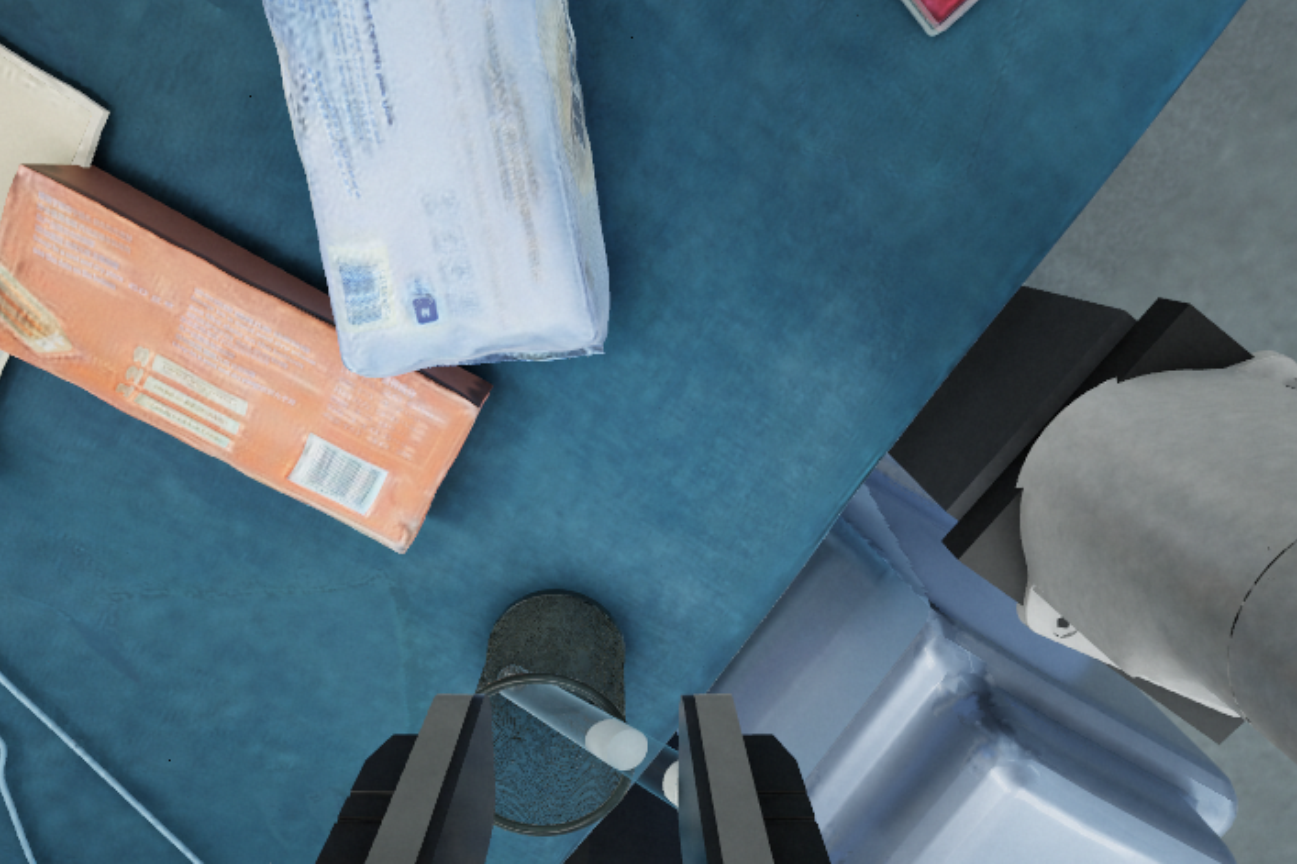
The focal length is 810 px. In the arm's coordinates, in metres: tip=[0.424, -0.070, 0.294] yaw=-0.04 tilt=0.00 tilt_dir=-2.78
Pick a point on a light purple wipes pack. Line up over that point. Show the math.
Light purple wipes pack: pixel (490, 129)
Going straight down, the gripper lands at: (617, 338)
Gap right in the image ≈ -0.044 m
Gap up in the image ≈ 0.096 m
Image right, in the arm's axes = (cos(yaw), sin(yaw)) = (cos(-0.04), sin(-0.04)) = (0.999, -0.040)
Image up, in the arm's axes = (-sin(yaw), cos(yaw)) = (0.040, 0.999)
Move = gap right × image right + gap up × image up = -0.044 × (0.999, -0.040) + 0.096 × (0.040, 0.999) = (-0.040, 0.098) m
New position = tip + move = (0.424, -0.070) + (-0.040, 0.098) = (0.384, 0.028) m
Distance to move = √((-0.040)² + 0.098²) = 0.106 m
Lined up already (within 0.02 m)? 0.106 ≥ 0.02, so no
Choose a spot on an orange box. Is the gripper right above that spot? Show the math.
Orange box: pixel (228, 347)
Going straight down, the gripper lands at: (617, 338)
Gap right in the image ≈ -0.179 m
Gap up in the image ≈ 0.006 m
Image right, in the arm's axes = (cos(yaw), sin(yaw)) = (cos(-0.04), sin(-0.04)) = (0.999, -0.040)
Image up, in the arm's axes = (-sin(yaw), cos(yaw)) = (0.040, 0.999)
Move = gap right × image right + gap up × image up = -0.179 × (0.999, -0.040) + 0.006 × (0.040, 0.999) = (-0.179, 0.013) m
New position = tip + move = (0.424, -0.070) + (-0.179, 0.013) = (0.245, -0.057) m
Distance to move = √((-0.179)² + 0.013²) = 0.179 m
Lined up (within 0.02 m)? 0.179 ≥ 0.02, so no
